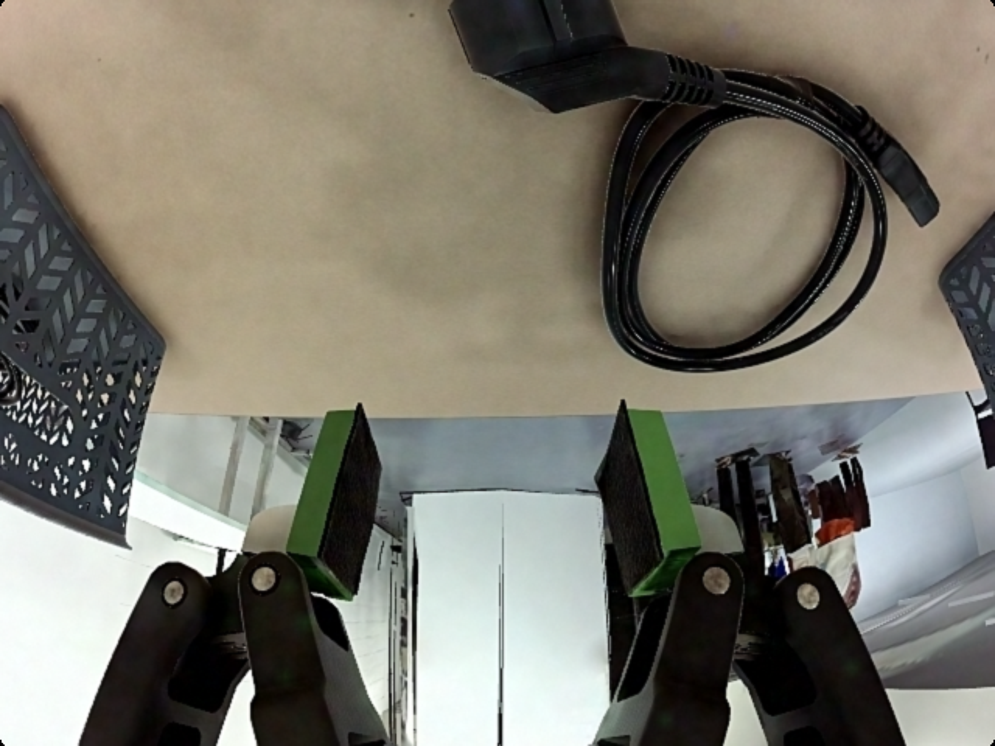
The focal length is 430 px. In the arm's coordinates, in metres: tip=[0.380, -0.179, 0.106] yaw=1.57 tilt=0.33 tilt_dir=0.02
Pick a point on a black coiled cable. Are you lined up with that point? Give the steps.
Black coiled cable: at (543, 41)
Where the gripper would land: (489, 202)
Offset right in the picture ≈ 0.012 m
Offset up in the picture ≈ 0.072 m
Picture right, in the arm's axes = (cos(yaw), sin(yaw)) = (cos(1.57), sin(1.57)) = (0.001, 1.000)
Picture up, in the arm's axes = (-sin(yaw), cos(yaw)) = (-1.000, 0.001)
Move = offset right × picture right + offset up × picture up = 0.012 × (0.001, 1.000) + 0.072 × (-1.000, 0.001) = (-0.072, 0.012) m
Goal = tip + move = (0.380, -0.179) + (-0.072, 0.012) = (0.308, -0.167) m
Length of the move = √((-0.072)² + 0.012²) = 0.073 m
Lined up (within 0.02 m)? 0.073 ≥ 0.02, so no
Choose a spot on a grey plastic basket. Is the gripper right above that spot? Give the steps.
Grey plastic basket: at (66, 264)
Where the gripper would land: (489, 202)
Offset right in the picture ≈ -0.232 m
Offset up in the picture ≈ 0.005 m, after correcting for the viewing angle (in raw pixels, the point is below the landing spot)
Picture right, in the arm's axes = (cos(yaw), sin(yaw)) = (cos(1.57), sin(1.57)) = (0.001, 1.000)
Picture up, in the arm's axes = (-sin(yaw), cos(yaw)) = (-1.000, 0.001)
Move = offset right × picture right + offset up × picture up = -0.232 × (0.001, 1.000) + 0.005 × (-1.000, 0.001) = (-0.005, -0.232) m
Goal = tip + move = (0.380, -0.179) + (-0.005, -0.232) = (0.375, -0.411) m
Length of the move = √((-0.005)² + (-0.232)²) = 0.232 m
Lined up (within 0.02 m)? 0.232 ≥ 0.02, so no
